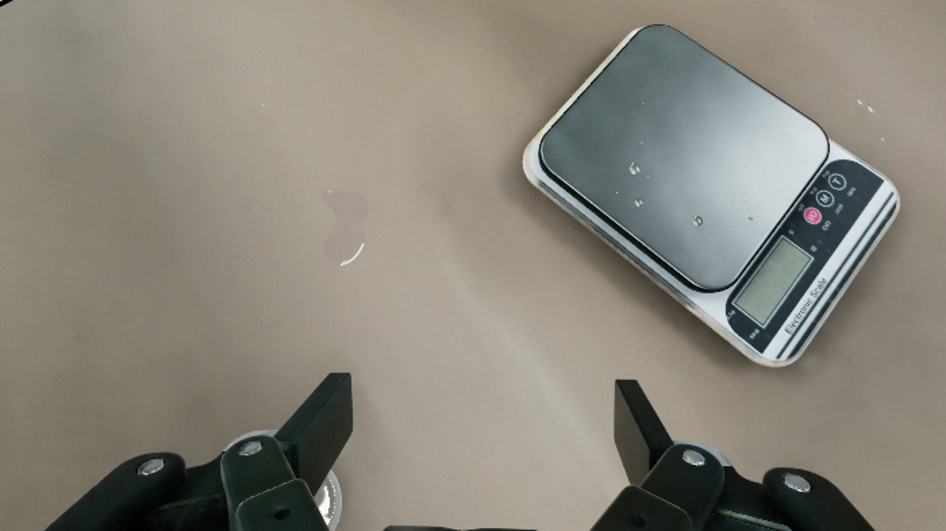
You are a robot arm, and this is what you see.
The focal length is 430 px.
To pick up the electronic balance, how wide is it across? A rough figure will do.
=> About 6 inches
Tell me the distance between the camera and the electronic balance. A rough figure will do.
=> About 10 inches
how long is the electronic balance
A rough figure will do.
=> About 8 inches
